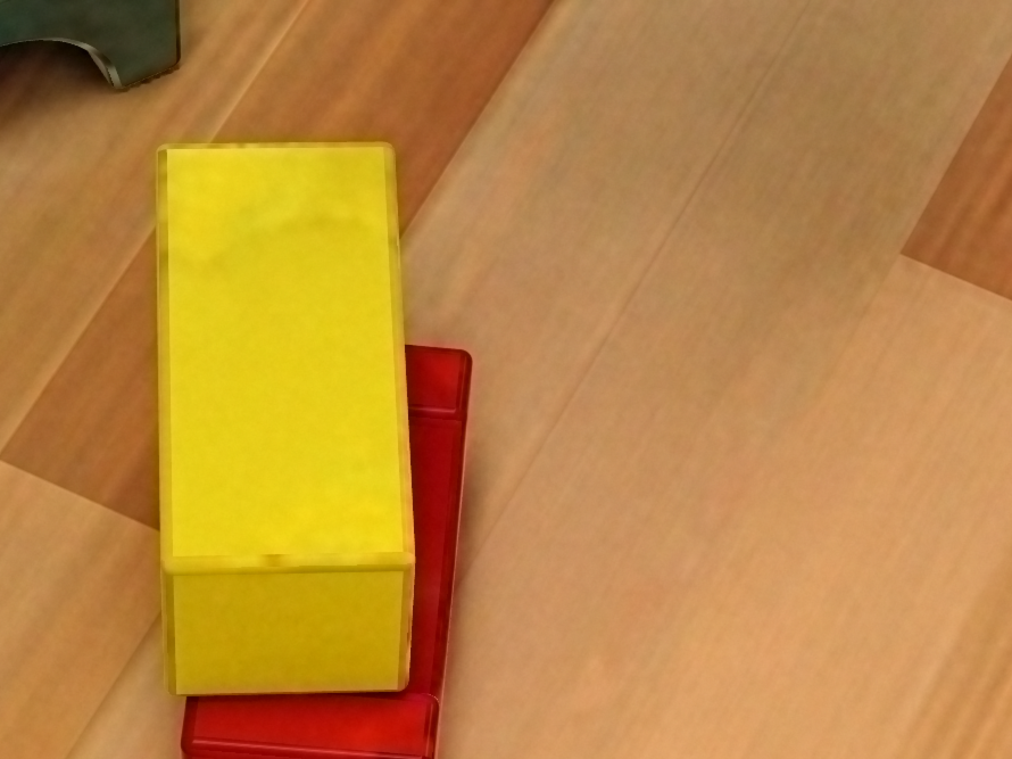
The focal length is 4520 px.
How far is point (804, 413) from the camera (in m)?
0.59
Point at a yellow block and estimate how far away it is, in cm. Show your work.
Pixel: (300, 593)
Edge pixels: (280, 142), (289, 693)
Size in the image = sqrt((289 - 280)^2 + (693 - 142)^2) = 551 px
Real size ≈ 6.6 cm
Distance = focal length * real size / size in the image = 4520 * 6.6 / 551 = 54.1 cm
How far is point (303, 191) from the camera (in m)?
0.53
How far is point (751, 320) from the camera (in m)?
0.60
